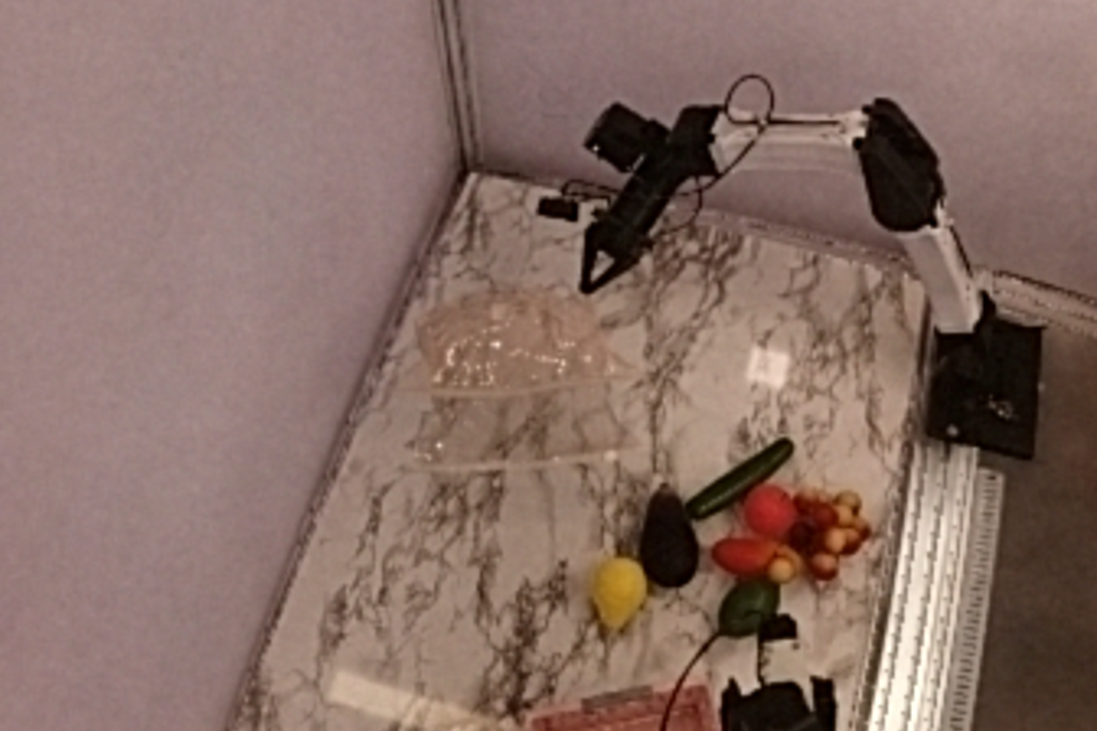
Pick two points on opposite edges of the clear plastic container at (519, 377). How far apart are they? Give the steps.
Actual span ≈ 26.3 cm
Edges: (395, 386), (642, 369)
Span in pixels = √((642 − 395)² + (386 − 369)²) = 248 px
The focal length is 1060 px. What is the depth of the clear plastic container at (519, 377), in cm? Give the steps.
Depth = focal length × actual span / span in pixels = 1060 × 26.3 / 248 = 112.4 cm
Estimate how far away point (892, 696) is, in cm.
122.3
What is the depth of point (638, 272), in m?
1.49
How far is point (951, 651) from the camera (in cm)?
124.7
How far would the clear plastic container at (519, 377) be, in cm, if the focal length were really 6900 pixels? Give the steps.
Depth = focal length × actual span / span in pixels = 6900 × 26.3 / 248 = 731.7 cm
